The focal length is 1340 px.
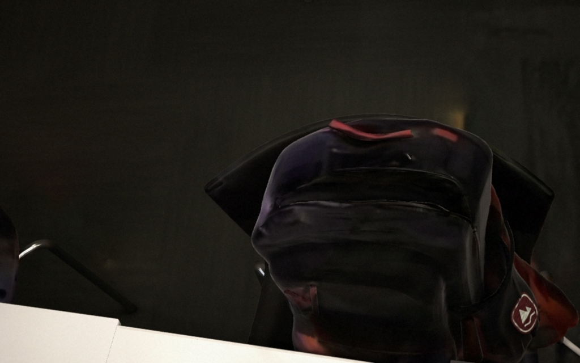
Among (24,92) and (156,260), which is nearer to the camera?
(156,260)

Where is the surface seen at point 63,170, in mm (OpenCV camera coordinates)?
(-478, -23, 2826)

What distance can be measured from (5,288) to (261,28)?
99.5cm

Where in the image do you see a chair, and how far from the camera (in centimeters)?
(7, 235), 219.5 centimeters

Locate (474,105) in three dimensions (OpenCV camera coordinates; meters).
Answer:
(0.379, -0.156, 2.751)

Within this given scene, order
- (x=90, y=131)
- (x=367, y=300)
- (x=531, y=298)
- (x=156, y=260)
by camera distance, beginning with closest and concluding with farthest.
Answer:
(x=367, y=300)
(x=531, y=298)
(x=156, y=260)
(x=90, y=131)

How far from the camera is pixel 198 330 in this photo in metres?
2.594

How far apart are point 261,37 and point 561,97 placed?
659 millimetres

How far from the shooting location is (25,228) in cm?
276.8

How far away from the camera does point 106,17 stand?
3.013 meters

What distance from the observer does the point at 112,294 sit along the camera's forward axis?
2.519m

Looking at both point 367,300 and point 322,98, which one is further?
point 322,98

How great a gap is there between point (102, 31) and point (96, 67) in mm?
98

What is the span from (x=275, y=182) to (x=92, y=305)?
1055mm

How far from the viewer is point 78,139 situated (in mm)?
2860

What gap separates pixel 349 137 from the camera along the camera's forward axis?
5.475 ft

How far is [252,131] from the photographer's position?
110.31 inches

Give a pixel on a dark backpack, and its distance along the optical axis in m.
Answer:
[407, 209], 1.623 m

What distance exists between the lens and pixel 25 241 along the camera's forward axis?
2.753 metres
